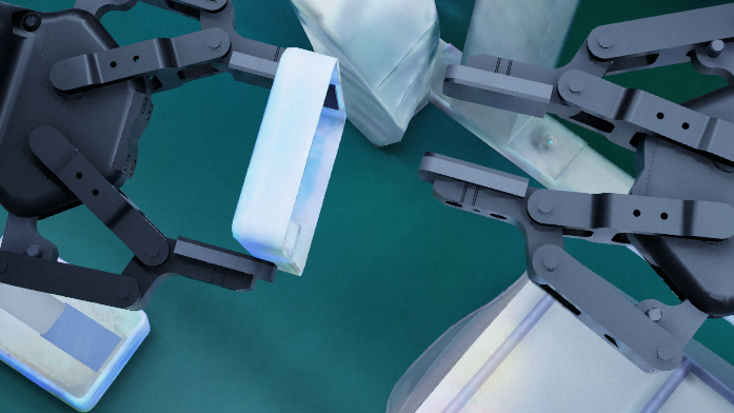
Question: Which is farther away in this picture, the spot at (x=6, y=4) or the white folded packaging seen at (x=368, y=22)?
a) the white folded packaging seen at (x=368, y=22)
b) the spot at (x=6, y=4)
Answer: a)

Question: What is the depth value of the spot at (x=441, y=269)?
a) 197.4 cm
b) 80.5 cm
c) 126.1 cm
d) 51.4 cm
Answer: b)

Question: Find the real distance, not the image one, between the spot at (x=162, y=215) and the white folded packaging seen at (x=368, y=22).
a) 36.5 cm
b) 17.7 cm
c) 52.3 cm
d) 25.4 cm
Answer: b)

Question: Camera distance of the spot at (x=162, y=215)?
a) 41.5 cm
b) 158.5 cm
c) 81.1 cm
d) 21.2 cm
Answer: c)

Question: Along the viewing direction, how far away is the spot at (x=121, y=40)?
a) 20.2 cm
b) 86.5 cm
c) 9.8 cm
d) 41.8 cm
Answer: b)

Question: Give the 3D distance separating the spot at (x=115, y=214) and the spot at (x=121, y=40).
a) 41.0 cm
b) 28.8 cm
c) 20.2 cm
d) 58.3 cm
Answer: a)

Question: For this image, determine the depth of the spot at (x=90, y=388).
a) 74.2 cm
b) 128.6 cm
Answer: a)

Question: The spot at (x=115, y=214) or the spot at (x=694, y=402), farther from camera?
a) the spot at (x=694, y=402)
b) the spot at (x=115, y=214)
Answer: a)

